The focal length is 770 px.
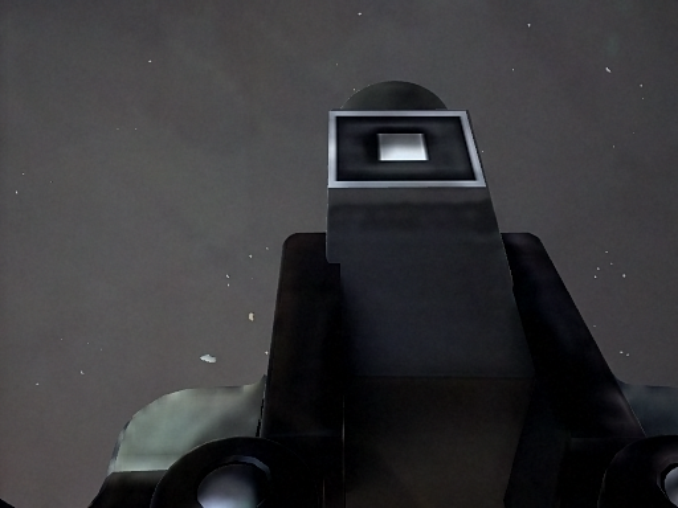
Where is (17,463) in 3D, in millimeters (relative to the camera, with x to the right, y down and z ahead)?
(-133, 87, 318)

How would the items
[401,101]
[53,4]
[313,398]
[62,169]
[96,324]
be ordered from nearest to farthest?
[313,398]
[401,101]
[53,4]
[62,169]
[96,324]

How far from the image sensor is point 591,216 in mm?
225

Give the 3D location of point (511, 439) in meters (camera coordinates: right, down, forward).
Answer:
(0.017, 0.019, 0.077)

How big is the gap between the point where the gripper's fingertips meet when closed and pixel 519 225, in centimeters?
13.9

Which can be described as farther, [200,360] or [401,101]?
[200,360]

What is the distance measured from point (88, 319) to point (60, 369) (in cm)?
3.1

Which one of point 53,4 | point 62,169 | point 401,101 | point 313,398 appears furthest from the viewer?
point 62,169

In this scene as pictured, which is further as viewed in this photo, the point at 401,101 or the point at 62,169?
the point at 62,169

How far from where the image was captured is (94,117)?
211mm

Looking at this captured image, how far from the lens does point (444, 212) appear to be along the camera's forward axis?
0.090 metres

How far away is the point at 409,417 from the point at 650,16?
0.150 m

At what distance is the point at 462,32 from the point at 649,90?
52 mm

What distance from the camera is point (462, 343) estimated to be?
74 millimetres

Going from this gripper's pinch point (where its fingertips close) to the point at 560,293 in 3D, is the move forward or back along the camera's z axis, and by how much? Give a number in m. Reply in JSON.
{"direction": "back", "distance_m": 0.019}

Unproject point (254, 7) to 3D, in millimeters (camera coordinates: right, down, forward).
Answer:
(-21, -61, 189)

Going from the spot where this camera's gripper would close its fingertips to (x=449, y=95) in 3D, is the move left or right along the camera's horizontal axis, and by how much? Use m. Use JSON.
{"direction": "right", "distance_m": 0.020}

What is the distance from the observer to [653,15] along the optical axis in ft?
0.611

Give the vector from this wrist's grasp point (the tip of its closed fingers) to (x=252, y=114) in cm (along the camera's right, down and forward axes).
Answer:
(-3.2, -4.3, 11.1)

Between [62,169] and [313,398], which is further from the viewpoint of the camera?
[62,169]

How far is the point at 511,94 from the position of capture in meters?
0.201

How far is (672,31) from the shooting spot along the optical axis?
0.189 m

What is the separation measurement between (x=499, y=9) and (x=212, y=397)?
0.485ft

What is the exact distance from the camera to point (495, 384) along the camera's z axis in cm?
7.1

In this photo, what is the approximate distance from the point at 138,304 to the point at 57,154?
0.198 ft

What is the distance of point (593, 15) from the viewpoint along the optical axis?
0.187 metres

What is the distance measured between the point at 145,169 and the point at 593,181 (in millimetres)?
128
